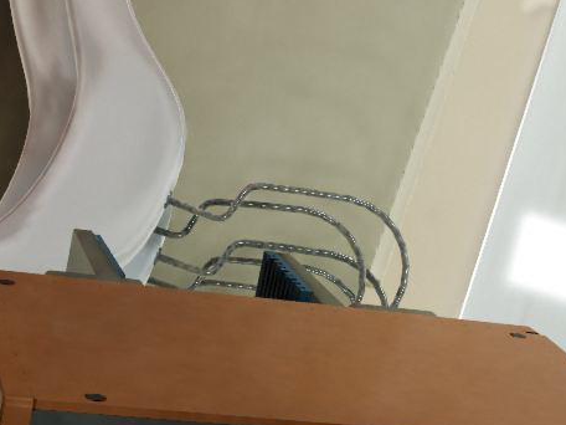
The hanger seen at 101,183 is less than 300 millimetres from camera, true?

no

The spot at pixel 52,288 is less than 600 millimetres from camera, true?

yes

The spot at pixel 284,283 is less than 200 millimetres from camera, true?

no

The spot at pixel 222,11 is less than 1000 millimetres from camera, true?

yes

